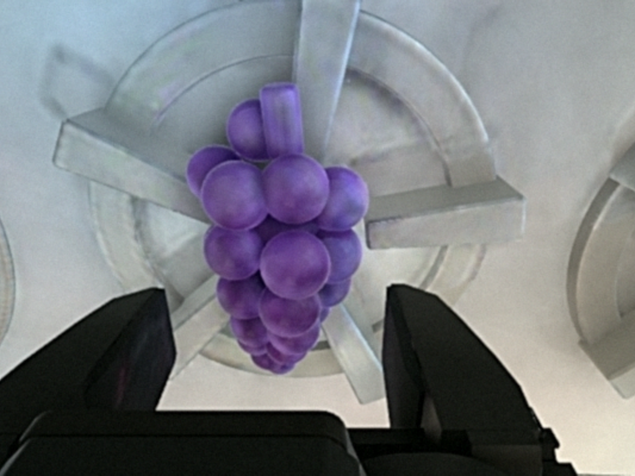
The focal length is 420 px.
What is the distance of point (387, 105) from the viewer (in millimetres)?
127

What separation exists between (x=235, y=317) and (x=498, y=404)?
71 millimetres

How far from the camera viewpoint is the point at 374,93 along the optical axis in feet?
0.411

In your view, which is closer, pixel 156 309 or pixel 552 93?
pixel 156 309

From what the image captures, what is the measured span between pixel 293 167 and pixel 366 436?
2.21 inches

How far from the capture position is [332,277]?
108mm

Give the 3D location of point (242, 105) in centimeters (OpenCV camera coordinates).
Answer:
(-1.8, -3.2, 10.3)

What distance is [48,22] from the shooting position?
0.389 feet

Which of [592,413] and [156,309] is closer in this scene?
[156,309]

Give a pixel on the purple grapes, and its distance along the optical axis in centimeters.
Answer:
[284,295], 9.9 centimeters

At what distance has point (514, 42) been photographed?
0.392 feet

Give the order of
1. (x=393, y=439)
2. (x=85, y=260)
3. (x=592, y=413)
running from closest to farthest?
1. (x=393, y=439)
2. (x=85, y=260)
3. (x=592, y=413)

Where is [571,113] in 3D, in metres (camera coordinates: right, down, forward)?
(0.077, -0.038, 0.128)

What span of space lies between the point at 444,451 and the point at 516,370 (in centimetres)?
13.0

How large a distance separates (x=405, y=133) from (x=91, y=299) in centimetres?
12.8

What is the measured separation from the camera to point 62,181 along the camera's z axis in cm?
13.9

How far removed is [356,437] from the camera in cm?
6.8

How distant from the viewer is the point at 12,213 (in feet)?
0.473
